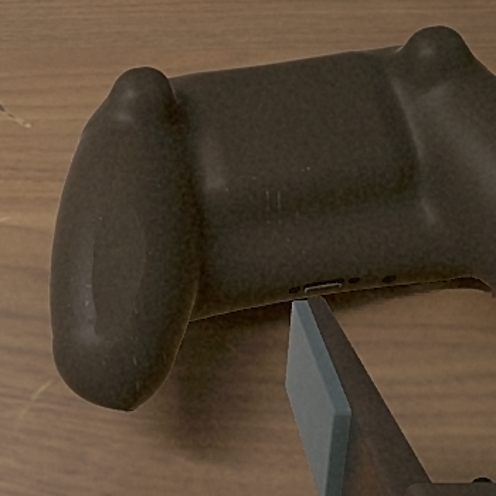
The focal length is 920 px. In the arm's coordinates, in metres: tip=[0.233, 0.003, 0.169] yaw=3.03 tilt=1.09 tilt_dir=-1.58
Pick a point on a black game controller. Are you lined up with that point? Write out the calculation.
Black game controller: pixel (125, 292)
Spot straight below the gripper: (167, 486)
Offset right in the image ≈ 0.000 m
Offset up in the image ≈ 0.028 m
Image right, in the arm's axes = (cos(yaw), sin(yaw)) = (cos(3.03), sin(3.03)) = (-0.994, 0.111)
Image up, in the arm's axes = (-sin(yaw), cos(yaw)) = (-0.111, -0.994)
Move = offset right · image right + offset up · image up = 0.000 · (-0.994, 0.111) + 0.028 · (-0.111, -0.994) = (-0.003, -0.028) m
Goal = tip + move = (0.233, 0.003) + (-0.003, -0.028) = (0.230, -0.025) m
Distance to move = √((-0.003)² + (-0.028)²) = 0.028 m
Lined up (within 0.02 m)? 0.028 ≥ 0.02, so no
